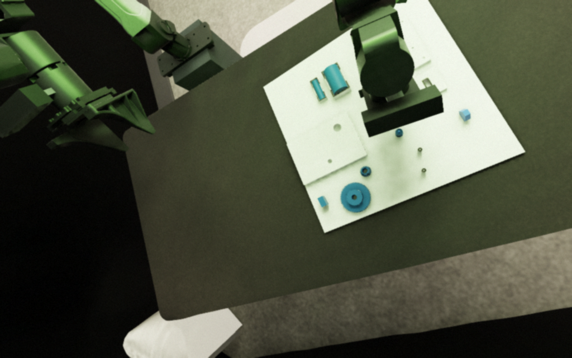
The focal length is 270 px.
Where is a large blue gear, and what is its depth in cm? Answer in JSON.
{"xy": [353, 207], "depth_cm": 55.6}
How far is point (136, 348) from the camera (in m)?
1.255
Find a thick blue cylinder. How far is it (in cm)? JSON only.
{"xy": [337, 76], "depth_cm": 56.6}
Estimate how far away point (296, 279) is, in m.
0.612
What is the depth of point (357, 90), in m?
0.579
